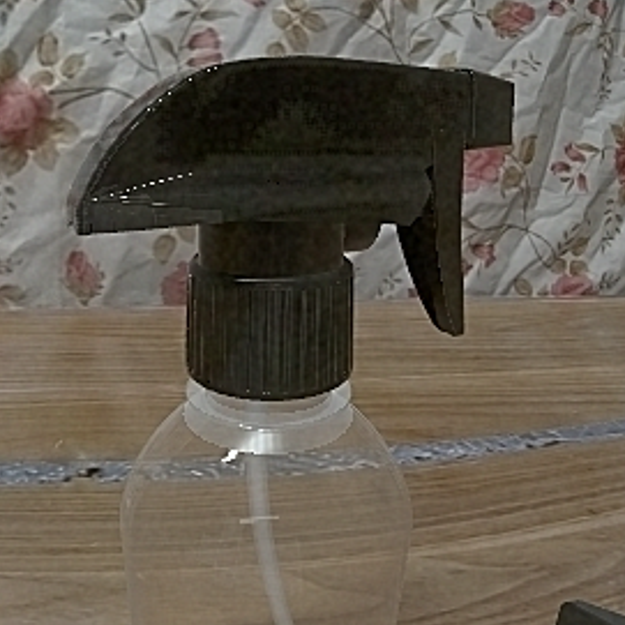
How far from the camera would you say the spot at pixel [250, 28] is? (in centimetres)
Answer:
In camera coordinates, the spot at pixel [250, 28] has a depth of 49 centimetres.
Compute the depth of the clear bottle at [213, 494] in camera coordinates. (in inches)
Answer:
The clear bottle at [213, 494] lies at roughly 4 inches from the camera.
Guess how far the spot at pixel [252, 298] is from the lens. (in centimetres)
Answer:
Along the camera's viewing axis, the spot at pixel [252, 298] is 10 centimetres out.
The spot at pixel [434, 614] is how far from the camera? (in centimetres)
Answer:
The spot at pixel [434, 614] appears at a camera distance of 22 centimetres.
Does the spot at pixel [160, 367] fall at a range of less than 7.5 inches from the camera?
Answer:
no
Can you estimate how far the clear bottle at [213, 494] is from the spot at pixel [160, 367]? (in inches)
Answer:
Measured point to point, the spot at pixel [160, 367] and the clear bottle at [213, 494] are 13 inches apart.
